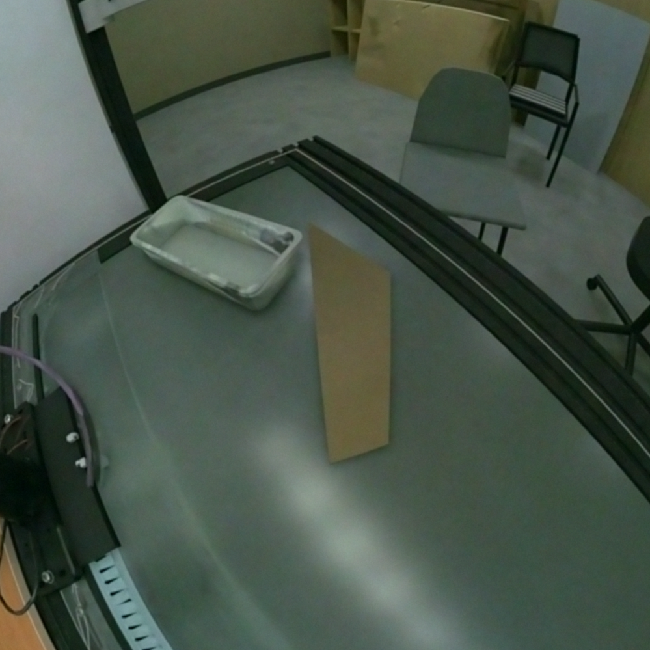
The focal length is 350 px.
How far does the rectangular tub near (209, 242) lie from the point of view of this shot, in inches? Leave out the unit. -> 15.6
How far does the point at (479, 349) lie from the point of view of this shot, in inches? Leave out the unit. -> 11.5
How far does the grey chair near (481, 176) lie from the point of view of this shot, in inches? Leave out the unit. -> 37.1
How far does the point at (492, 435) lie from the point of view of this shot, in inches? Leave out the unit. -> 9.8
